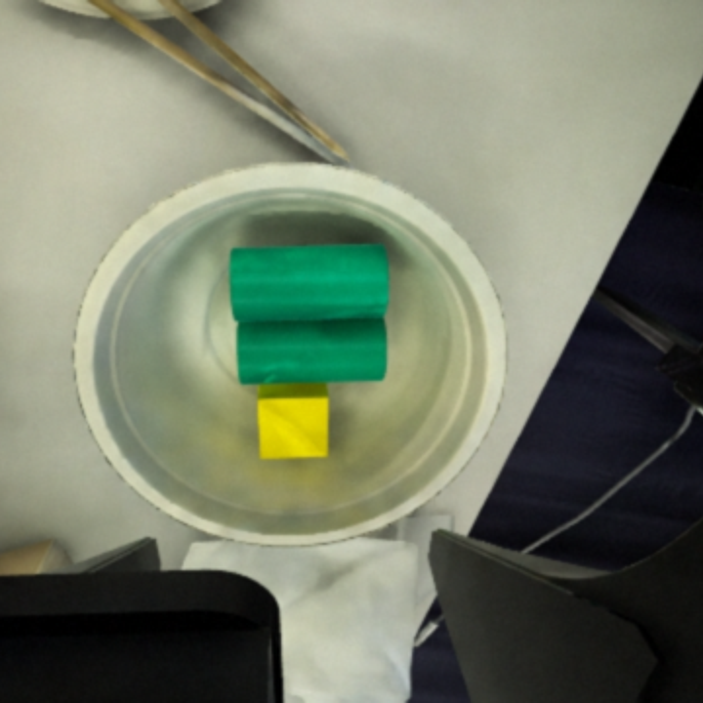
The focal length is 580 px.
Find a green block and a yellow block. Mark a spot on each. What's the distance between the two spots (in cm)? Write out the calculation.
Green block: pixel (301, 356), depth ≈ 22.8 cm
Yellow block: pixel (282, 405), depth ≈ 23.6 cm
Gap across the image ≈ 2.2 cm
Depth gap = 23.6 - 22.8 = 0.8 cm
Total distance = √(gap across the image² + depth gap²) = √(2.2² + 0.8²) = 2.3 cm
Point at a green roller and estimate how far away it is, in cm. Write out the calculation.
Position in the image: (319, 295)
Opposite edges: (230, 284), (388, 280)
Size in pixels = √((388 - 230)² + (284 - 280)²) = 158 px
Actual size ≈ 5.9 cm
Depth = focal length × actual size / size in pixels = 580 × 5.9 / 158 = 21.7 cm
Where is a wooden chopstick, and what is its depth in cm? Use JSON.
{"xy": [247, 67], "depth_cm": 19.6}
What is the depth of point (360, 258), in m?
0.217
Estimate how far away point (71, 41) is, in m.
0.210
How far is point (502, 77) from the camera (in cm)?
21.9
